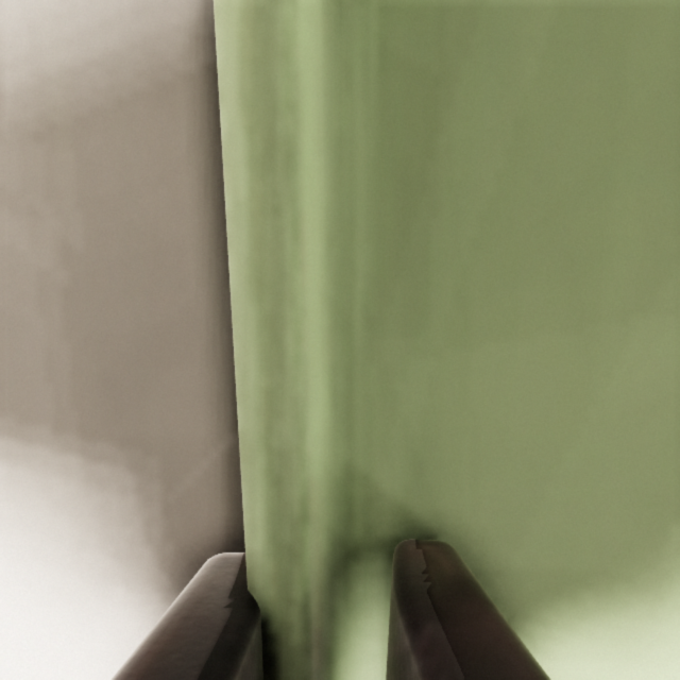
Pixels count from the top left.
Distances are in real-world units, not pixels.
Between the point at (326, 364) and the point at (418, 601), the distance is 0.7 inches.
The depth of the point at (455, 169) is 2.4 inches.
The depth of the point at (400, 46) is 2.3 inches.
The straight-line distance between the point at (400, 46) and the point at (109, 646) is 2.4 inches.
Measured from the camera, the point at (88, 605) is 3.0 inches away.
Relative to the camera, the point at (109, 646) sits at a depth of 3.0 inches.
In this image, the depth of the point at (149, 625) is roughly 3.0 inches.
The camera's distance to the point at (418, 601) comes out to 2.3 inches.
